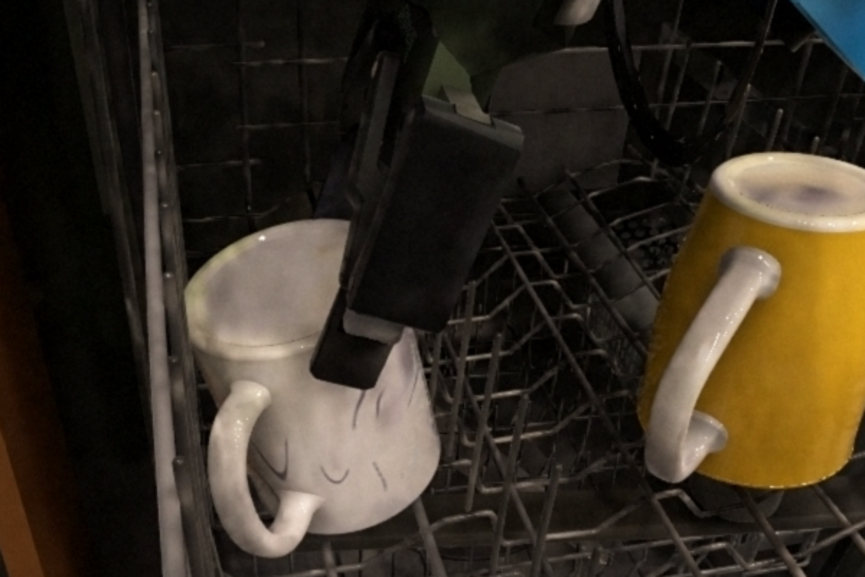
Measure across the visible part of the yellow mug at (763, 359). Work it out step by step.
Real span ≈ 12.7 cm
Edges: (737, 484), (807, 154)
Span in pixels = √((807 − 737)² + (484 − 154)²) = 337 px
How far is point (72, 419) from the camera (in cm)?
55.7
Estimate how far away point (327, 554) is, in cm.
37.7
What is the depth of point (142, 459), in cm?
58.6
